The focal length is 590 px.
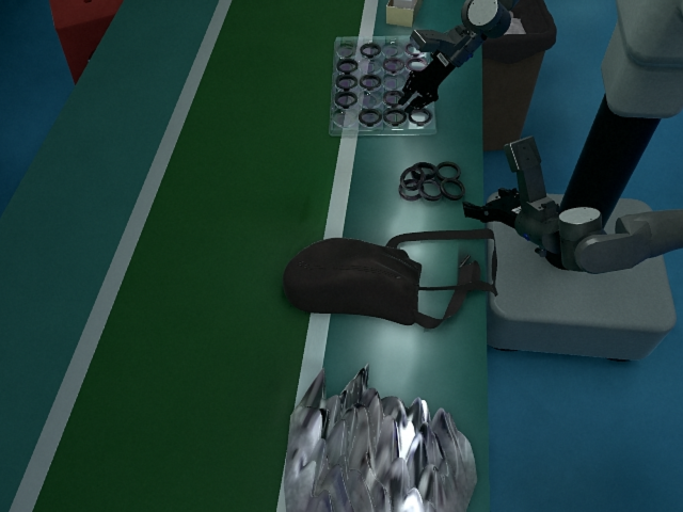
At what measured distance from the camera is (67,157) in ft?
4.71

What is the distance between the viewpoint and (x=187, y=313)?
1.17 meters

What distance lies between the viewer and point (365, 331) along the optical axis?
113.2 cm

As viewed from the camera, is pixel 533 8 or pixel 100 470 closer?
pixel 100 470

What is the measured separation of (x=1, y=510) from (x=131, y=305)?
408 mm

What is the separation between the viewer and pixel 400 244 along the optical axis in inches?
48.93

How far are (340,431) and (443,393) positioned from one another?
202 mm

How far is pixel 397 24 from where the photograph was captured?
5.484 ft

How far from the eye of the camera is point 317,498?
935 millimetres

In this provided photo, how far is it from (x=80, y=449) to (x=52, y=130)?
84.6 centimetres

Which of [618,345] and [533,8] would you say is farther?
[533,8]

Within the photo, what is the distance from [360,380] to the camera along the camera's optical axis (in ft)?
3.41

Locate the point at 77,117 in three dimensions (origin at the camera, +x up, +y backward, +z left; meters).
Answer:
(0.353, -1.516, 0.675)

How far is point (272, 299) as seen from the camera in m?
1.18

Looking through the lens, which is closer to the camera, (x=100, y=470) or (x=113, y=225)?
(x=100, y=470)

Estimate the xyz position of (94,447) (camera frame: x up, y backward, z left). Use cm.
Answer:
(-33.2, -102.8, 42.8)

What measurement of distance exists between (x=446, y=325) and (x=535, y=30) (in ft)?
4.39
